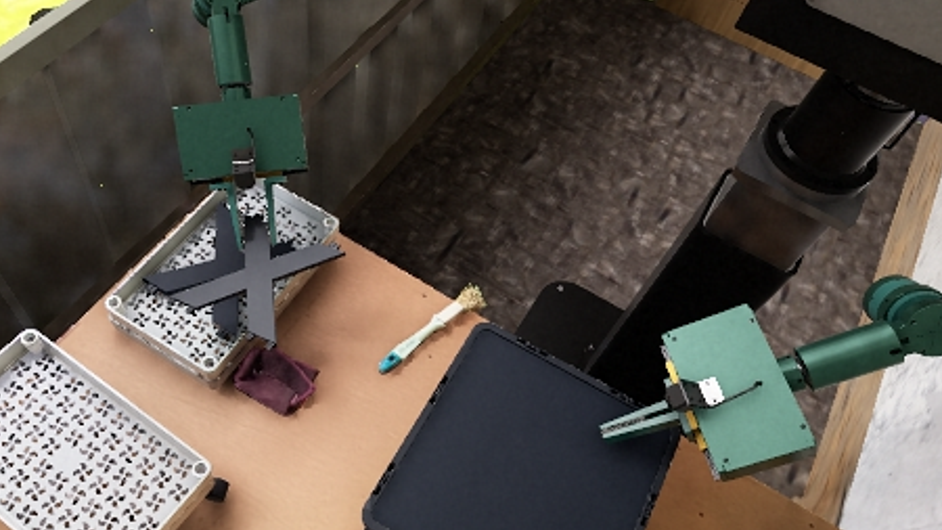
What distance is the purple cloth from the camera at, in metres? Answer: 0.950 meters
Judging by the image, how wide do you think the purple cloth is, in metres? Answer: 0.094 meters
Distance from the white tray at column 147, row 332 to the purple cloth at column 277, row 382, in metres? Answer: 0.171 meters
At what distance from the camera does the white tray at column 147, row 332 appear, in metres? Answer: 0.918 meters
